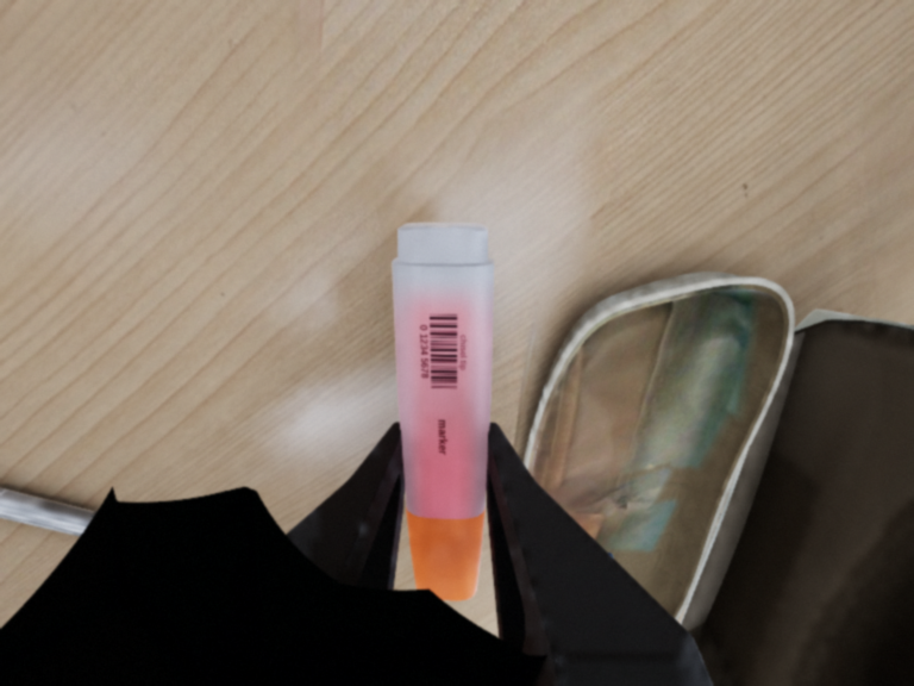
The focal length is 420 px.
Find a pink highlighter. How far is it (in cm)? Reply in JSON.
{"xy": [451, 338], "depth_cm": 10.2}
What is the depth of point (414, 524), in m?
0.13
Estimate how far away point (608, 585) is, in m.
0.06
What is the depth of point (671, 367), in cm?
19.4
